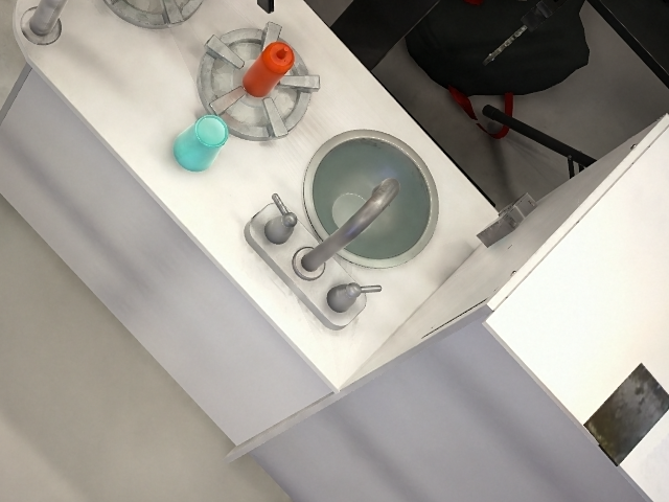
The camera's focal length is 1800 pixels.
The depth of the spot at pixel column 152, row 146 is 1.97 m.
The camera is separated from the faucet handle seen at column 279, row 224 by 1.95 m.
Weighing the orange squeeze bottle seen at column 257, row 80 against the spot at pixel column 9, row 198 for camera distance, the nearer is the orange squeeze bottle seen at column 257, row 80.
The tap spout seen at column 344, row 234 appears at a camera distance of 1.87 m.
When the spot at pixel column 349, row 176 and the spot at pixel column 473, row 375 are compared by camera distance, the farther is the spot at pixel column 349, row 176.
